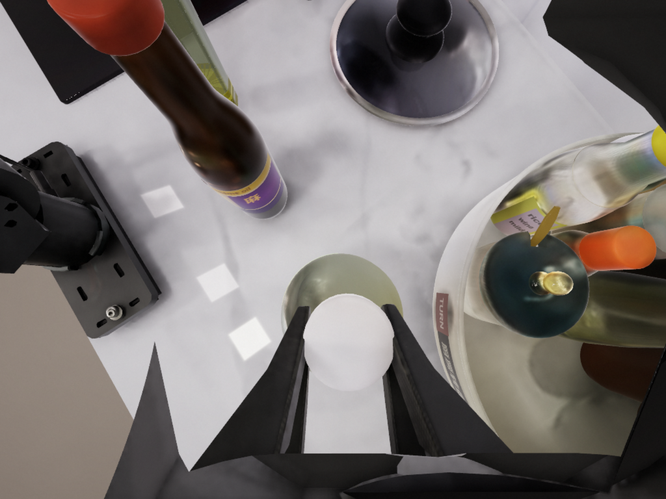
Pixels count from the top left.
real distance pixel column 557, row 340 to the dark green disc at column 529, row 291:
0.126 metres
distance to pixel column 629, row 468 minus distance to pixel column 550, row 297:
-0.170 metres
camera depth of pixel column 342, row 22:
0.312 metres
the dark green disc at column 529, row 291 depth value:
0.184 metres
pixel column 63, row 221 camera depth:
0.225 metres
